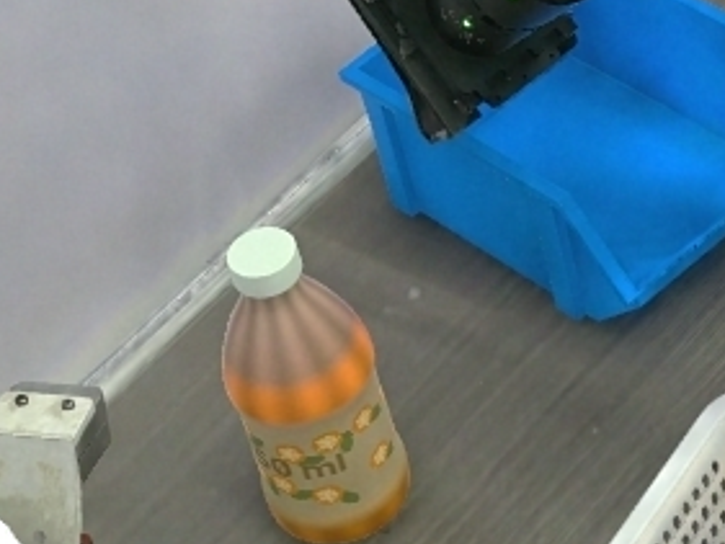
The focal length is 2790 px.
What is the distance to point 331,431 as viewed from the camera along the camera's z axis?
1.457 meters

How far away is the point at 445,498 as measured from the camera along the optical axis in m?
1.530

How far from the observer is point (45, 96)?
1.577m

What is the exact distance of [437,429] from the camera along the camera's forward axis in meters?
1.567

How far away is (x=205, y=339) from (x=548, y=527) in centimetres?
26.7

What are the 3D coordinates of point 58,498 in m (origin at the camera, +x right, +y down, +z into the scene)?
(-0.122, 0.091, 1.114)

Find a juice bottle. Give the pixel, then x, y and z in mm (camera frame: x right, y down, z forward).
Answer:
(339, 434), at (-12, 85, 1460)

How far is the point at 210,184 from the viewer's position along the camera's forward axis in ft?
5.625

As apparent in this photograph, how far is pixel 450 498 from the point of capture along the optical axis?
60.19 inches

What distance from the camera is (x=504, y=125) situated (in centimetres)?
173.0

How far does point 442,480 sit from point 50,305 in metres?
0.268

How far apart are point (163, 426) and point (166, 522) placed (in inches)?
2.89

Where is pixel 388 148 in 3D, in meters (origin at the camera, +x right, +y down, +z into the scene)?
(0.015, -0.073, 1.657)

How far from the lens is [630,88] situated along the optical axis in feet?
5.672
